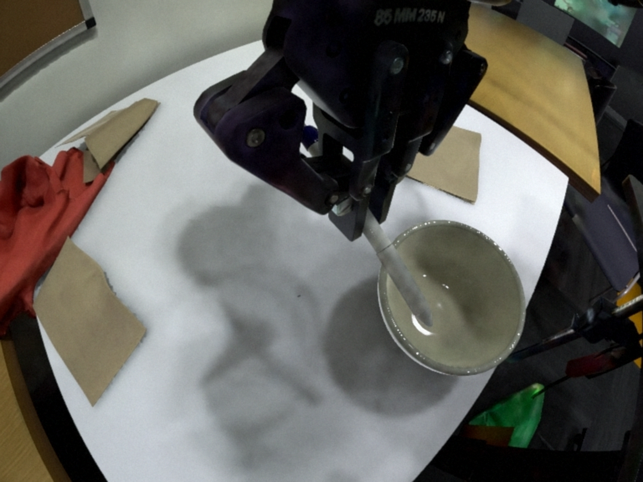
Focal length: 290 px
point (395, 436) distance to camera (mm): 196
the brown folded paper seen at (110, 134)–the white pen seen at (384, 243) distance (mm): 432
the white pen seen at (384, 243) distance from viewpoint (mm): 150
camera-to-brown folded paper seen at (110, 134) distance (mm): 337
